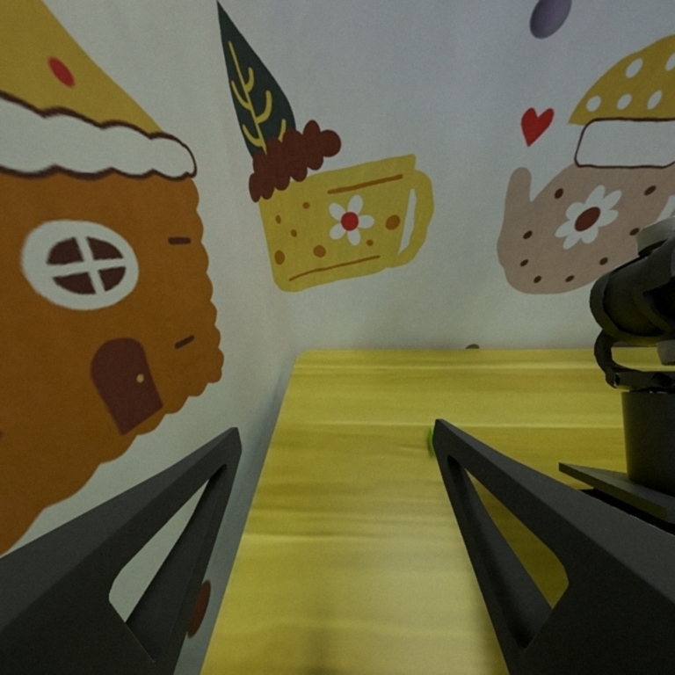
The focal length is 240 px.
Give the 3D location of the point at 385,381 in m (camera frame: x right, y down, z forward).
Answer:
(0.088, 0.081, 0.441)

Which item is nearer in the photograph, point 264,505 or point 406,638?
point 406,638

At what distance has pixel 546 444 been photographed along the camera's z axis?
0.332m

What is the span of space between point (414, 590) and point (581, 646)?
237 mm

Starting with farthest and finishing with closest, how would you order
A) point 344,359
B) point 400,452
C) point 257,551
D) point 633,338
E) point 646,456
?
point 344,359, point 400,452, point 257,551, point 633,338, point 646,456

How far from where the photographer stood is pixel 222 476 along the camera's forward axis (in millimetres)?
96

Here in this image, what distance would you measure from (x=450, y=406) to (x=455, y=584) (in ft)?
0.722

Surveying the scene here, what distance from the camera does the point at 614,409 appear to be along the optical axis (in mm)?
382

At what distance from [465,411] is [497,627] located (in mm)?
350

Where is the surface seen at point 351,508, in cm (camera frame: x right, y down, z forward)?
(1.5, 19.1, 26.9)

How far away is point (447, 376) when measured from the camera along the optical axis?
0.451 metres

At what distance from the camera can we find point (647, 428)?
139 millimetres

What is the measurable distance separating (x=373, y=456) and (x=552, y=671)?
280 millimetres

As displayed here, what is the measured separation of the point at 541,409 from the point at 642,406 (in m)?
0.292

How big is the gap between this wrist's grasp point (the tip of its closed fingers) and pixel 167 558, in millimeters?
69

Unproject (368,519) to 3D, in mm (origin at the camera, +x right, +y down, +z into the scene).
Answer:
(34, 197, 259)

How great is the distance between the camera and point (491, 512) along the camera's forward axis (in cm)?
26.4

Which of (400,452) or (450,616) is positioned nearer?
(450,616)

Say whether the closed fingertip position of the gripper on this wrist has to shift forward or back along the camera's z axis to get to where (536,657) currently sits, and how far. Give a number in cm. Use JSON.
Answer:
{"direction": "back", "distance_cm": 5.3}

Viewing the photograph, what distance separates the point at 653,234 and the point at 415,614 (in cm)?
33.4

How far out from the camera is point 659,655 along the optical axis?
0.035 metres

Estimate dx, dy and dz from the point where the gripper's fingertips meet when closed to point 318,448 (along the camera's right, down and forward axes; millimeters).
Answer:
(-26, 109, 220)

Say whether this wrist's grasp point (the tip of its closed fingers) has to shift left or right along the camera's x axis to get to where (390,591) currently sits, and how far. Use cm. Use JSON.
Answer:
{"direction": "right", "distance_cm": 4.8}

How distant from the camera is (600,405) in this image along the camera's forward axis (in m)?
0.389

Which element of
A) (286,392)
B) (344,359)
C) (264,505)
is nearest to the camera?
(264,505)

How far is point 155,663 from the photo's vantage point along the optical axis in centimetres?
6.2
